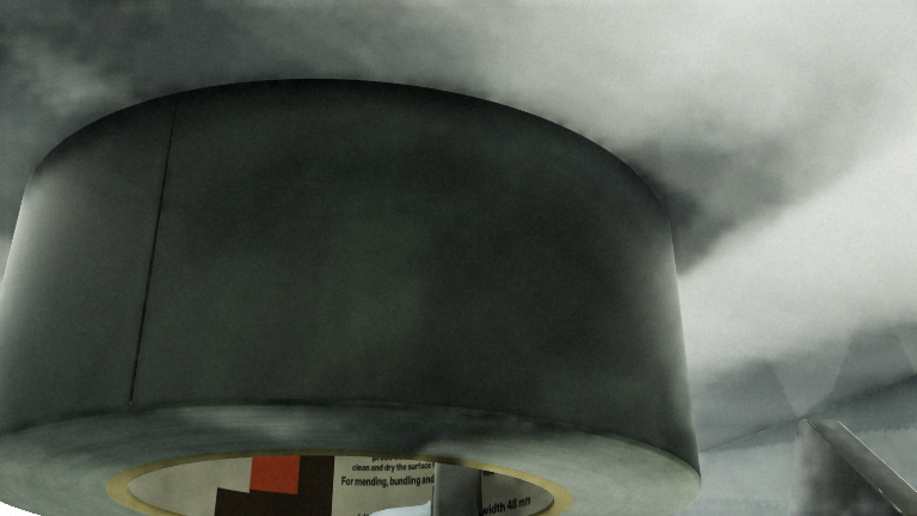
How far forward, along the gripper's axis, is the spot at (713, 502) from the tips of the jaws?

The spot at (713, 502): 141mm.

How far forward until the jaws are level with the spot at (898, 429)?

Still 81mm.

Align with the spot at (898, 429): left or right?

Easy: right.

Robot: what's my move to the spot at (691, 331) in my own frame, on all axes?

Estimate: 26mm right, 6mm up and 56mm forward.

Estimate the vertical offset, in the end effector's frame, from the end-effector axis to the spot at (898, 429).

Move the gripper 32mm down.

